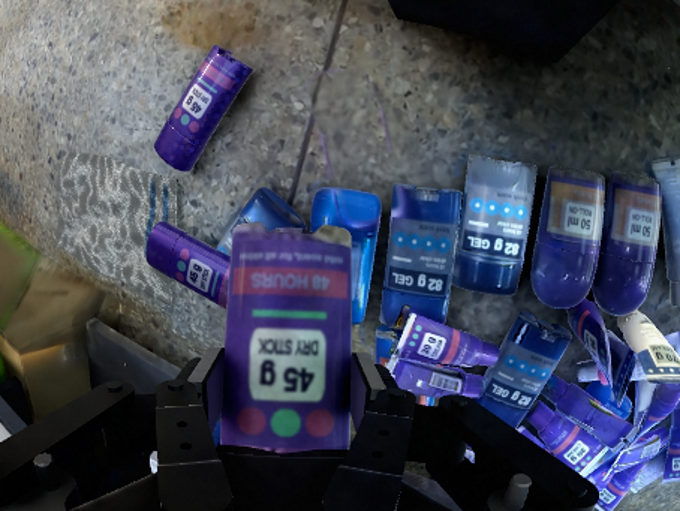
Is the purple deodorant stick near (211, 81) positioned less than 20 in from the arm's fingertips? yes
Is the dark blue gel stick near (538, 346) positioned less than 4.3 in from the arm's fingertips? no
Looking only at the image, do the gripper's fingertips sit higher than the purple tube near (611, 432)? yes
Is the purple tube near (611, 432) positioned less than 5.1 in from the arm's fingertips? no
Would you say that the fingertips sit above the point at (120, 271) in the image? no
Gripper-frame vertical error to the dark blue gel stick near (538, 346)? down: 1.7 in
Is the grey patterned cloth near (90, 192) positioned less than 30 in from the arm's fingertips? yes
